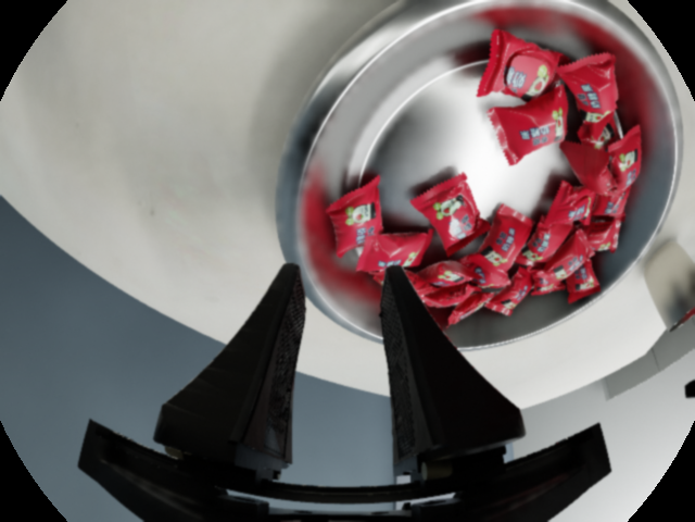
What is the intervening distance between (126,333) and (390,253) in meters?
0.585

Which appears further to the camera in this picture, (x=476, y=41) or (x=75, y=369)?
(x=75, y=369)

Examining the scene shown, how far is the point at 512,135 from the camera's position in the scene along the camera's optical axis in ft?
0.290

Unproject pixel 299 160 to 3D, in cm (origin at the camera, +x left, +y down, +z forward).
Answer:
(1.6, -3.2, 8.0)

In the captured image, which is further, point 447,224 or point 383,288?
point 447,224

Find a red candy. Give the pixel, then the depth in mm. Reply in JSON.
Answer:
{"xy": [365, 218], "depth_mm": 122}

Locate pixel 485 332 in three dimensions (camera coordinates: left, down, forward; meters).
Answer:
(-0.112, 0.058, 0.188)

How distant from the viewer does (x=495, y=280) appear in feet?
0.510

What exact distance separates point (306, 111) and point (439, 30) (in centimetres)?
4.7

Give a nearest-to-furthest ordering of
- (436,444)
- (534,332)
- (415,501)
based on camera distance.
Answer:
(436,444), (534,332), (415,501)

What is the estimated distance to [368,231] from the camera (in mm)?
129

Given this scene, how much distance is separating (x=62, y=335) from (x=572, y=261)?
0.751 m

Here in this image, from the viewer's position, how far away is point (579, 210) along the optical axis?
0.341 ft

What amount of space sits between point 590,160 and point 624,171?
0.089 feet

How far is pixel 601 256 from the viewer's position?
0.129 m

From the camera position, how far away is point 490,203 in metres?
0.127

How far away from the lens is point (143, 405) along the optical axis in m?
0.366

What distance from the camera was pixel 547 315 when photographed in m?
0.166
